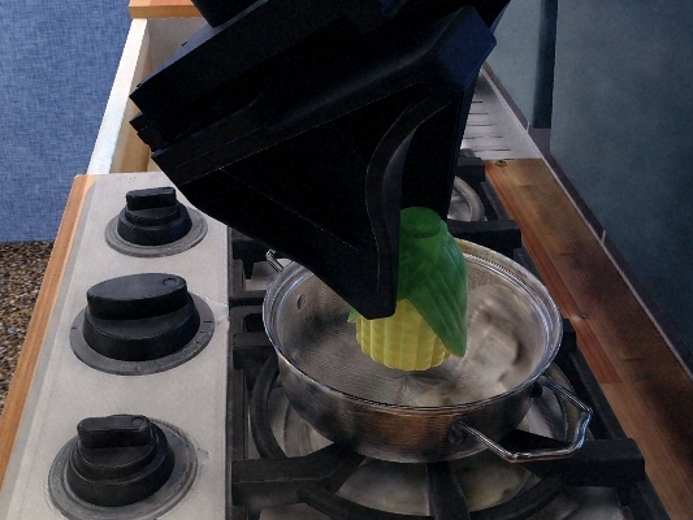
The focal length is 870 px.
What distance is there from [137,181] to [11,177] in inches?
36.39

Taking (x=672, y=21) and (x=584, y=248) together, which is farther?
(x=584, y=248)

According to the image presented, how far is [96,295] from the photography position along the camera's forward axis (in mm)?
340

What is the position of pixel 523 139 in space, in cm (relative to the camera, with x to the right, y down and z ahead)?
(11.1, -7.5, 54.7)

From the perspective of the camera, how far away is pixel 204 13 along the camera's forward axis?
0.207 m

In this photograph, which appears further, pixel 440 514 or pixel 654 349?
pixel 654 349

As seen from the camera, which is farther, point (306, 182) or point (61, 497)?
point (61, 497)

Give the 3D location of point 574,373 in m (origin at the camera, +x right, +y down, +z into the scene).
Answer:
(0.085, 0.043, 0.328)

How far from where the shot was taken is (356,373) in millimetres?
303

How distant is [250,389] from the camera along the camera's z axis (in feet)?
1.073

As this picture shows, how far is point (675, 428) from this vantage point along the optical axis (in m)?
0.334

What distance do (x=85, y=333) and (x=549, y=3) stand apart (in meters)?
0.260

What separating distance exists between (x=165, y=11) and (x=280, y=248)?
1.900 feet

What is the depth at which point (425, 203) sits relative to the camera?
27.7cm

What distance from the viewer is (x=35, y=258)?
1383 mm

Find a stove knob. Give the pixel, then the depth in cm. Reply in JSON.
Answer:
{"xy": [157, 299], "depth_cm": 34.2}

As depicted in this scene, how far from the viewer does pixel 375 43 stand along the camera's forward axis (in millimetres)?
246

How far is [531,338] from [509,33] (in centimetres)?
22.8
